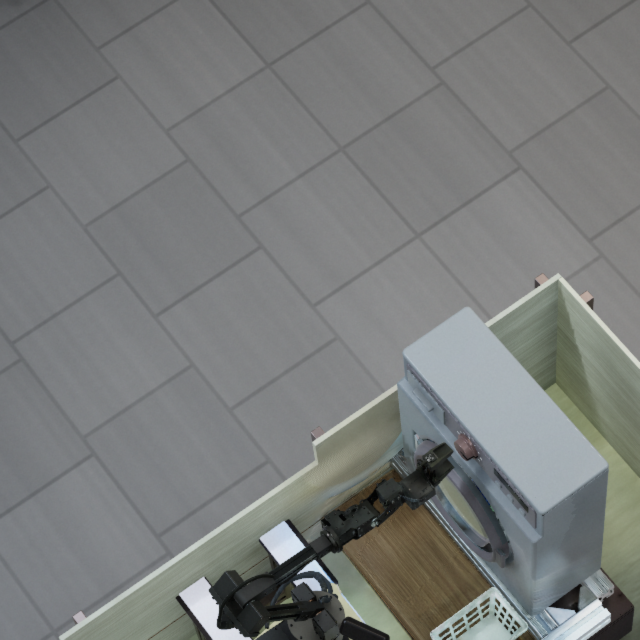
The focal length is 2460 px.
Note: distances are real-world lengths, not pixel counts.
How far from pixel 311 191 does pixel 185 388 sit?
23.09 inches

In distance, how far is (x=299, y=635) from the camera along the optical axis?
418.6cm

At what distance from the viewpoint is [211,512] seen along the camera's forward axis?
214.85 inches

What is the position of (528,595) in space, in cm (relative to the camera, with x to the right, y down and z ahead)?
(36.1, 47.7, 425.2)

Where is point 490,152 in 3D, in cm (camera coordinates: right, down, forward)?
(40.6, -39.9, 584.2)

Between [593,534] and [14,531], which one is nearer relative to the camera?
[593,534]

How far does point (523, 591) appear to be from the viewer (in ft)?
14.00

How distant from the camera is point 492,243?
18.783 feet

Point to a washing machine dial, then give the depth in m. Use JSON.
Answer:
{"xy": [471, 451], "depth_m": 4.047}

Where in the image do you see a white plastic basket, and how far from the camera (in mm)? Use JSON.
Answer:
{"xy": [485, 630], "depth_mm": 4361}

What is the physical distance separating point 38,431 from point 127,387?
226mm

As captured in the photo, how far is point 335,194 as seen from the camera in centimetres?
581.9

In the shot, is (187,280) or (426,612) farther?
(187,280)

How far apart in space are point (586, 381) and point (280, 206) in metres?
1.44

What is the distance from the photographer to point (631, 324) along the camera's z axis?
560.0 centimetres

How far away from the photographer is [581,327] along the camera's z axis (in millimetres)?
4405

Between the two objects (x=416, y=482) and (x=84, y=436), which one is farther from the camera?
(x=84, y=436)

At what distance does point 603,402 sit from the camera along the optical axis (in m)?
4.54
